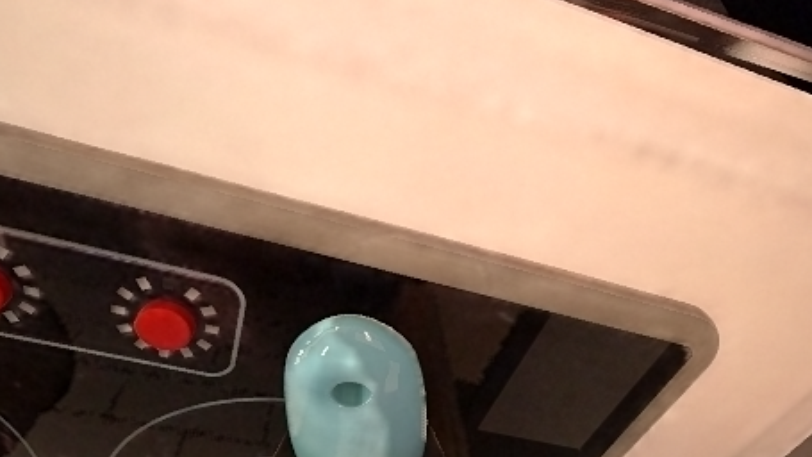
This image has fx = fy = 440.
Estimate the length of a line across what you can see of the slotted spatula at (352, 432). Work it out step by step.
Real size ≈ 1.9 cm
Opposite edges: (289, 432), (426, 432)
Size in the image = 426 - 289 = 137 px
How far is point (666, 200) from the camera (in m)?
0.085
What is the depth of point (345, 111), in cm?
7.6
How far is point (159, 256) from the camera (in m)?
0.086
